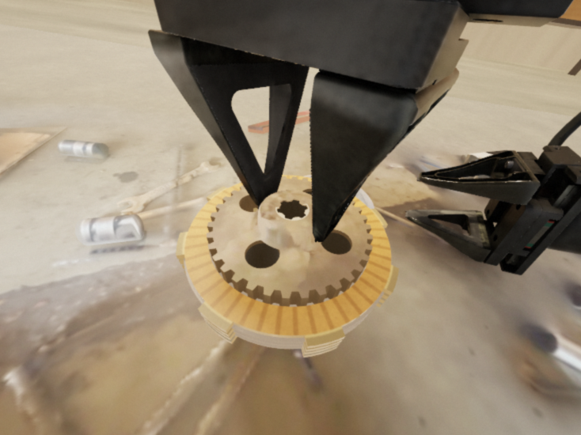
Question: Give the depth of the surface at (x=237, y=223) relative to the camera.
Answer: The camera is 11.1cm from the surface at (x=237, y=223).

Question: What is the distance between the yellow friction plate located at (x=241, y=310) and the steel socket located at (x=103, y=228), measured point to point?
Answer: Just about 18.2cm.

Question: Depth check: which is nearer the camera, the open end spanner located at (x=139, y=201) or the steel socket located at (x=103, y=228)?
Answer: The steel socket is closest.

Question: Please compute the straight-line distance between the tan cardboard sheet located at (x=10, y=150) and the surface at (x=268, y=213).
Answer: They're about 42.0cm apart.

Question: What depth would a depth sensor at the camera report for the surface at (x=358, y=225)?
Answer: The surface at (x=358, y=225) sits about 11.6cm away.

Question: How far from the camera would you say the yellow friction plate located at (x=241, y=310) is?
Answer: Estimated at 8.5cm.

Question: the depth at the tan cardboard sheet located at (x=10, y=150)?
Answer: 28.6cm, roughly.

